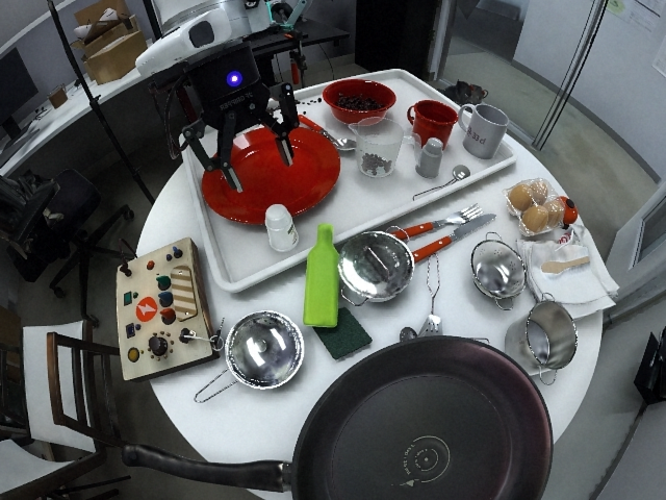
How far is the clear plastic cup at 374,131 from where the picture was taken in mm? Don't use digits.

four hundred ninety-three millimetres

How far does the camera sit from the red handled knife at 435,245 in mm? Don't use digits.

four hundred twenty-two millimetres

What's the depth to the small shaker bottle at 287,234 in mm? Don't use digits.

four hundred one millimetres

What is the distance between the dark frying pan at 350,448 and the office chair at 71,197, measured point to point in mm? Don't use digits.

one thousand three hundred ninety-two millimetres

Please tell me whether the wooden toy board at 149,330 or the office chair at 71,197 is farther from the camera.

the office chair

